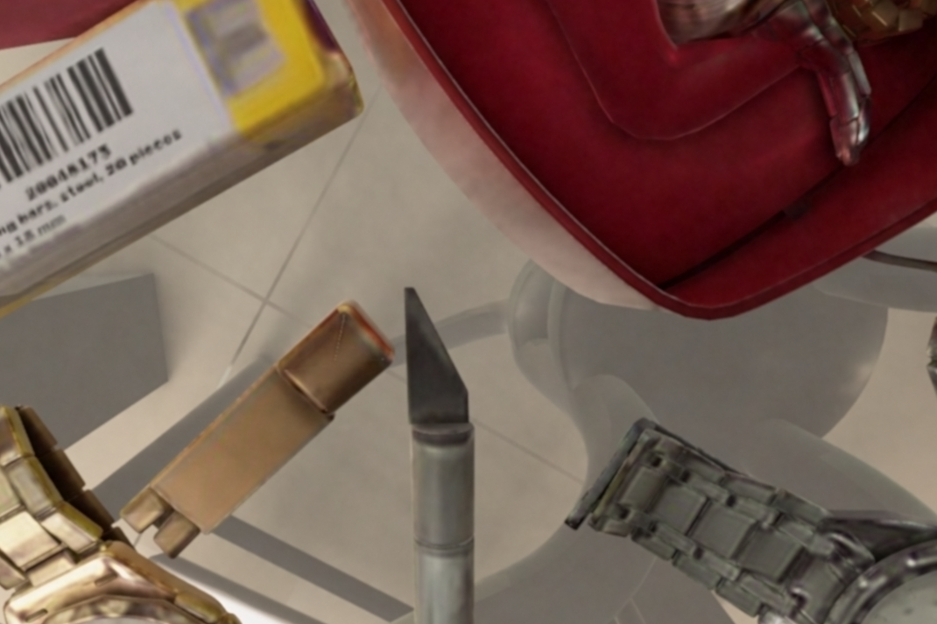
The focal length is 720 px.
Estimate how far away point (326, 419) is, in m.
0.14
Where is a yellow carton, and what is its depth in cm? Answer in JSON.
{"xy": [64, 204], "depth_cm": 11.4}
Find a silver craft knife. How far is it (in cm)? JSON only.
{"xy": [444, 412], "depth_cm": 14.2}
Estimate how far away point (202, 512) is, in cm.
14.5
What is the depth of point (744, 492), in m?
0.14
